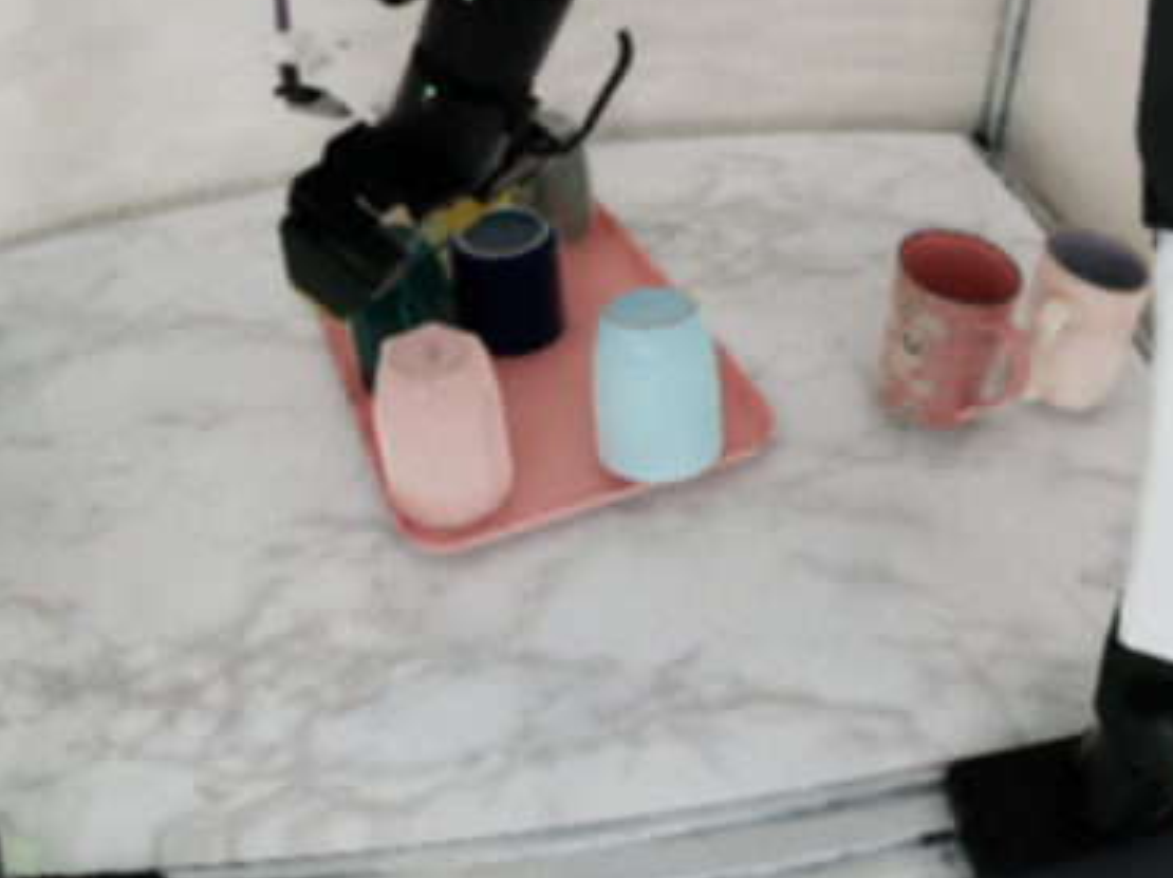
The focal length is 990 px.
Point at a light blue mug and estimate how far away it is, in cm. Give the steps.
Pixel: (657, 372)
Endpoints: (650, 289), (661, 481)
Apparent size = √((661 - 650)² + (481 - 289)²) = 192 px
True size ≈ 12.1 cm
Distance = focal length · true size / apparent size = 990 · 12.1 / 192 = 62.4 cm
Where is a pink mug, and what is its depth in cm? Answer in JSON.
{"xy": [420, 378], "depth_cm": 55.1}
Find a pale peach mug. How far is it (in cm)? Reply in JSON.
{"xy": [1060, 302], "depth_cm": 59.1}
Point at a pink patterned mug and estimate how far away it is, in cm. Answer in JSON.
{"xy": [917, 343], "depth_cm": 60.9}
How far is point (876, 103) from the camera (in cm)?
95.8
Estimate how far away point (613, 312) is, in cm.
58.5
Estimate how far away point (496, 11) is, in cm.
33.9
